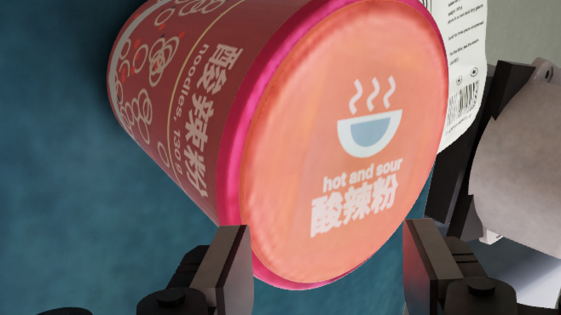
the point at (288, 301) side relative to gripper (left/right): left
Vertical direction from the gripper axis to the point at (288, 301) in wrist view: down
the point at (288, 301) depth from viewpoint: 44.3 cm
axial distance tip to the point at (114, 66): 13.6 cm
fingertip offset to the point at (425, 86): 4.1 cm to the right, 2.8 cm up, 11.3 cm forward
lateral correction for the point at (114, 66): left
